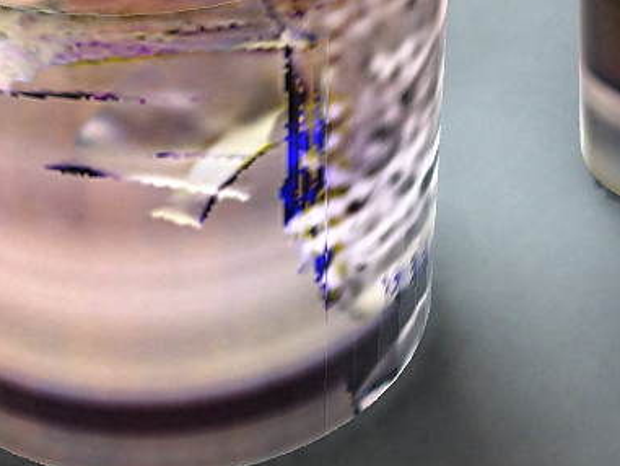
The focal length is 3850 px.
sensor-to-spot at 342,243 distance: 55.8 cm.
deeper object, the spot at 500,287 vs the spot at 218,21: The spot at 500,287.
camera range to the spot at 236,100: 52.7 cm.
the spot at 598,380 range from camera: 59.3 cm.
the spot at 236,100 ↔ the spot at 500,287 distance: 9.6 cm.
